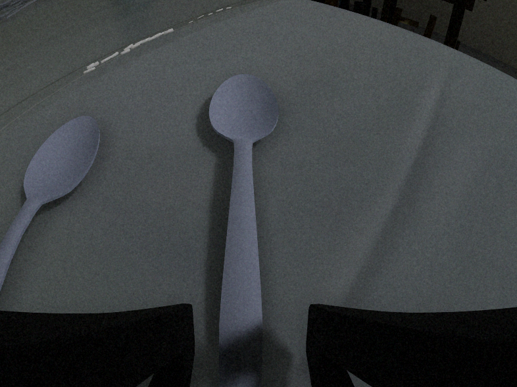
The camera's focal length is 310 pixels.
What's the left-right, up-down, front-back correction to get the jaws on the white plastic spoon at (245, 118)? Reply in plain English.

Looks like 0.1 centimetres to the left, 6.2 centimetres up and 7.4 centimetres forward.

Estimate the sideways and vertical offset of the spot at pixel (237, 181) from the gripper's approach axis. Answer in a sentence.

The sideways and vertical offset from the gripper's axis to the spot at pixel (237, 181) is 0.4 centimetres to the left and 3.5 centimetres up.

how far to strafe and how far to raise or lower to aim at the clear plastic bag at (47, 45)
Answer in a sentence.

Jog 17.7 centimetres to the left and 14.5 centimetres up.

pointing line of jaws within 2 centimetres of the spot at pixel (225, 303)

yes

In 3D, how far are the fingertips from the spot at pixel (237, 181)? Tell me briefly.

approx 5.0 centimetres

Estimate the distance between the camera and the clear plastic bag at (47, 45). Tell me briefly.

Approximately 22.7 centimetres.

